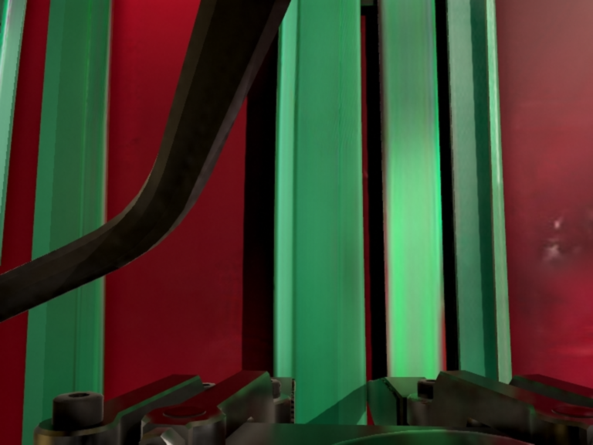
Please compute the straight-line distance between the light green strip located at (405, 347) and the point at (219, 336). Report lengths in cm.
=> I'd say 6.4 cm.
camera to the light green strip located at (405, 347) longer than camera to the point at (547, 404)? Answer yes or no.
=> yes
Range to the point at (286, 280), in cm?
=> I'd say 18.4 cm.
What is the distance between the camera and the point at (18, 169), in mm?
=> Around 208 mm.
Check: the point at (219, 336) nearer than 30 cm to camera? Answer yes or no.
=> yes
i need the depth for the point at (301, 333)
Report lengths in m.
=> The camera is 0.185 m from the point at (301, 333).
